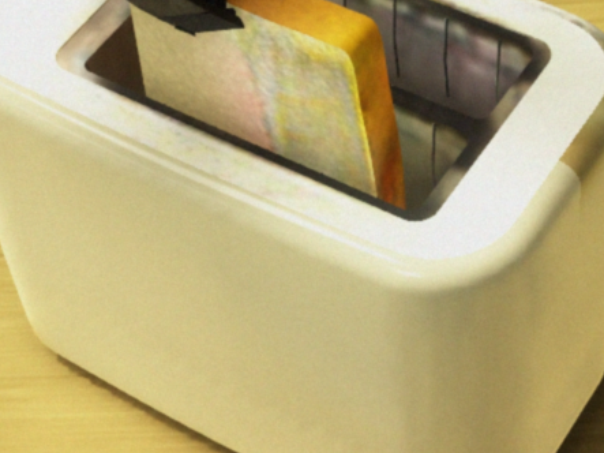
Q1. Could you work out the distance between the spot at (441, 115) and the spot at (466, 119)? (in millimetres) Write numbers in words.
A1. Eight millimetres

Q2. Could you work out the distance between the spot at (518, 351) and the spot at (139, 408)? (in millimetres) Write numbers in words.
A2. One hundred ninety-two millimetres

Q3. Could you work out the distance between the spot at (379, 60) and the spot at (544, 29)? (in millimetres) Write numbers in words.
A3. Eighty-three millimetres

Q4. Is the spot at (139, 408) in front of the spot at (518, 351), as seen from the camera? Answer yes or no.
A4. No

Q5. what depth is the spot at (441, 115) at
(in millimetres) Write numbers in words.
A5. Five hundred fifty-two millimetres

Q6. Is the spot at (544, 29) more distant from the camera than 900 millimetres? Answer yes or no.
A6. No

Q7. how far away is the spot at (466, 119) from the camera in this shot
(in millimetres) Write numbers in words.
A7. Five hundred fifty millimetres

